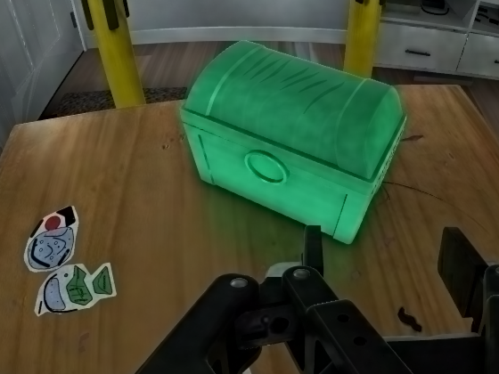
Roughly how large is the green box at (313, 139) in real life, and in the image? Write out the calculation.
Physical size ≈ 13.1 cm
Edges: (192, 86), (385, 172)
Size in pixels = √((385 − 192)² + (172 − 86)²) = 211 px
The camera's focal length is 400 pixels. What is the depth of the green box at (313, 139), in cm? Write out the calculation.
Distance = focal length × physical size / size in pixels = 400 × 13.1 / 211 = 24.8 cm
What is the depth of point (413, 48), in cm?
187.6
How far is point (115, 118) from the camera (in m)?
0.355
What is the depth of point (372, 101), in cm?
22.4
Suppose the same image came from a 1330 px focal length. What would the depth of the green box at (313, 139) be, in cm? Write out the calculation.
Distance = focal length × physical size / size in pixels = 1330 × 13.1 / 211 = 82.6 cm
